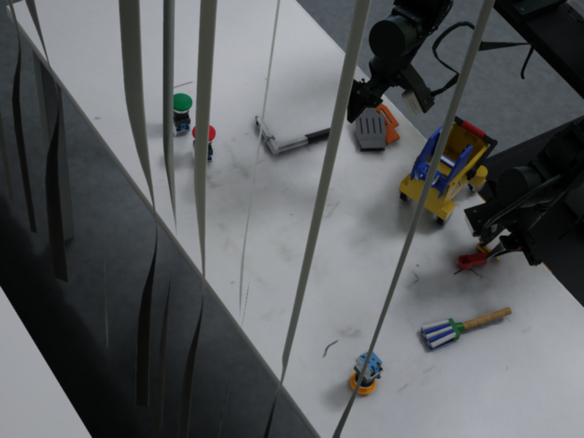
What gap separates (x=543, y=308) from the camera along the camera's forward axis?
1.757 meters

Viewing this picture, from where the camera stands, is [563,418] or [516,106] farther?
[516,106]

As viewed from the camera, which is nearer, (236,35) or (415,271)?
(415,271)

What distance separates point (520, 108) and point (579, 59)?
1.065 m

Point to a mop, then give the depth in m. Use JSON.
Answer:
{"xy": [439, 330], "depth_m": 1.685}

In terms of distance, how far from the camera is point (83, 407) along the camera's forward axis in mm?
2364

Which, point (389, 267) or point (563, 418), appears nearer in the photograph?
point (563, 418)

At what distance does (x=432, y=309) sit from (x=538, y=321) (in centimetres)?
18.2

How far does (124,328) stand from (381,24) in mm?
1211

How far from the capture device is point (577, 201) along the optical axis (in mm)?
2508

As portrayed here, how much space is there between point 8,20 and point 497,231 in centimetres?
187.8

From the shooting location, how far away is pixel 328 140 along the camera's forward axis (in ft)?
3.613

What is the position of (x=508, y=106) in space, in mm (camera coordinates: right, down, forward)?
(649, -336, 3095)

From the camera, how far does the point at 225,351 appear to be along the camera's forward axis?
249.3cm

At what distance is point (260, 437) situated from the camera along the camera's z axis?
2.368 meters

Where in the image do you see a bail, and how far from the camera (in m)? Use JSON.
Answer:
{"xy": [474, 129], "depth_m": 1.804}

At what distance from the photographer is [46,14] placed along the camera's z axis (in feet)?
6.712

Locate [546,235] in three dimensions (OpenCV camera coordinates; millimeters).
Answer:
(610, 40, 2479)

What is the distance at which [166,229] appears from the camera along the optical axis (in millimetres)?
1778
